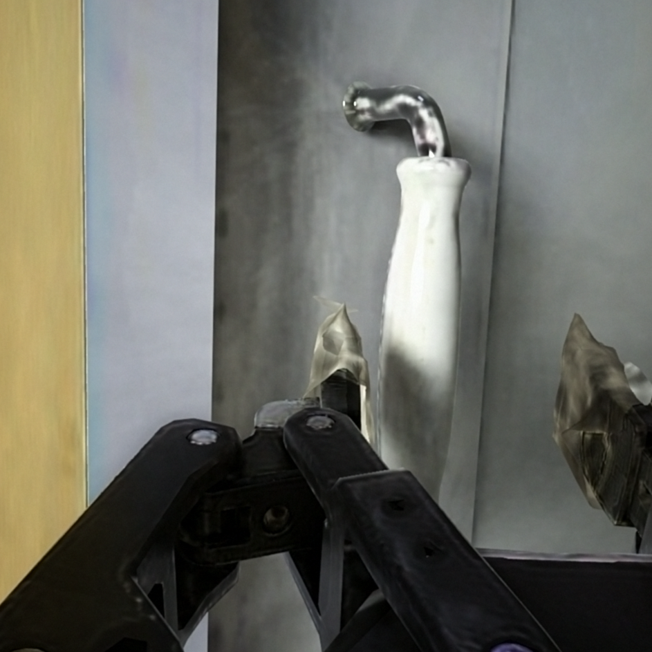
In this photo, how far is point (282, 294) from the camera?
0.621 ft

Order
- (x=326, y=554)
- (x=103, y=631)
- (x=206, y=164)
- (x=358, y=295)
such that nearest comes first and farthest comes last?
(x=103, y=631), (x=326, y=554), (x=206, y=164), (x=358, y=295)

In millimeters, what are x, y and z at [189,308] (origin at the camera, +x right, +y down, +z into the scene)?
(-27, -3, 147)

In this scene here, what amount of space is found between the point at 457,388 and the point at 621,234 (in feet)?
0.41

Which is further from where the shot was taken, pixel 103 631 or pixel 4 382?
pixel 4 382

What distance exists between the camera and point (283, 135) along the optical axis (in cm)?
18.3

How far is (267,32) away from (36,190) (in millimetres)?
68

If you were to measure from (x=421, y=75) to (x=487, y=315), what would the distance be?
8.3 cm

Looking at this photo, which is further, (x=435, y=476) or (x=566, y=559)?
(x=435, y=476)

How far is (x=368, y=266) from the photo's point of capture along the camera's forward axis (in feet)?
0.69

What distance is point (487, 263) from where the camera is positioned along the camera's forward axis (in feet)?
0.82

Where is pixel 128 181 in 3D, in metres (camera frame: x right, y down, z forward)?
(-0.036, -0.026, 0.135)

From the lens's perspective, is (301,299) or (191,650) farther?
(301,299)

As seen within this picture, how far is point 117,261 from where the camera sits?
135mm

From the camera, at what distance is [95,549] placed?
0.09m

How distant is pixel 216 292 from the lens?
0.575ft

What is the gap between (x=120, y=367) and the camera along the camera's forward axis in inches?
5.45

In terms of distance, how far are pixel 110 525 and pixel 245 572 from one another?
0.348 ft

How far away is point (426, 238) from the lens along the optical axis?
177 mm

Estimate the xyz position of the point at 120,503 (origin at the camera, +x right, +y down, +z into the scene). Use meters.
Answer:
(-0.027, 0.024, 0.099)

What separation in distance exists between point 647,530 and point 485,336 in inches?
5.33

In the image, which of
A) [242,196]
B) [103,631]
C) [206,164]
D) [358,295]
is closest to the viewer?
[103,631]

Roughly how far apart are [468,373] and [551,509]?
0.317ft
